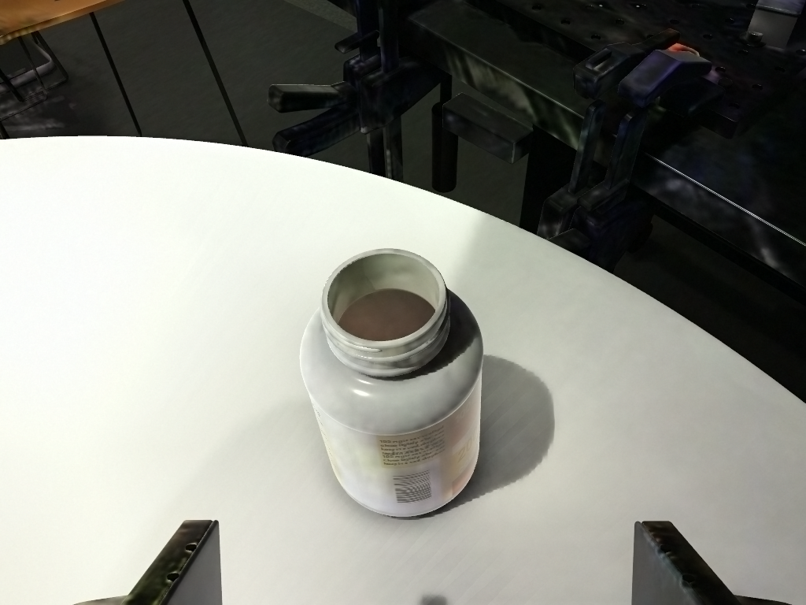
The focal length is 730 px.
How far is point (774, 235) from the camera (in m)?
0.390
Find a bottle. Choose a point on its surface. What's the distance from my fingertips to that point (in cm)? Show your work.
Where the fingertips would meet: at (424, 538), depth ~ 16.4 cm
Bottle: at (405, 358), depth ~ 19.7 cm
Ahead = object depth - fingertip depth = 19.7 - 16.4 = 3.3 cm
Right of the fingertips ~ -0.4 cm
Down from the fingertips ~ -3.8 cm
Total distance = sqrt(ahead**2 + right**2 + down**2) = sqrt(3.3**2 + (-0.4)**2 + (-3.8)**2) = 5.0 cm
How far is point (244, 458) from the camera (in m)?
0.281
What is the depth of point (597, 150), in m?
0.453
